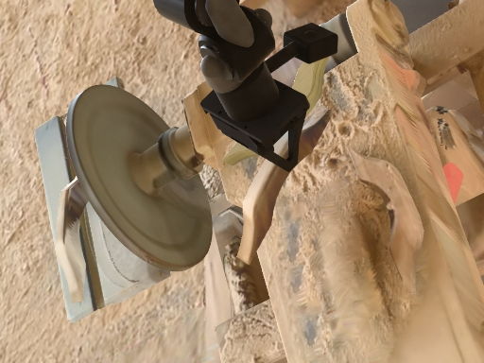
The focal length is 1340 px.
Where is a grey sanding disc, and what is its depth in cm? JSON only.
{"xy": [168, 235], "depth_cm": 166.6}
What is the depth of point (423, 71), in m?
1.687
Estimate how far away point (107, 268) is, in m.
1.684
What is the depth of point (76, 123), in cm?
160.9
